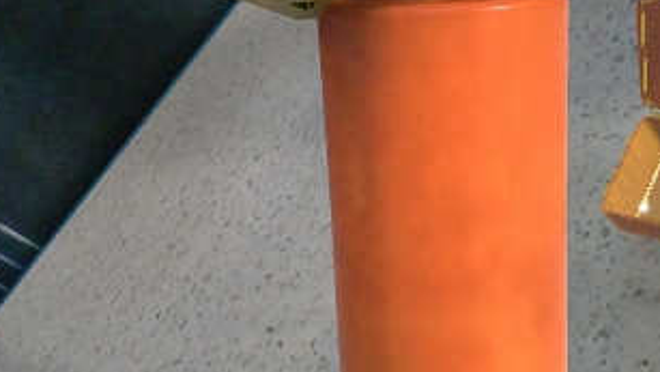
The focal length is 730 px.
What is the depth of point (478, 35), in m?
0.129
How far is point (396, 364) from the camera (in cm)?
14.6
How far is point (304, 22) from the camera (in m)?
0.493
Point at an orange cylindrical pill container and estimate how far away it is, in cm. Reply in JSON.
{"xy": [454, 291], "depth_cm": 13.9}
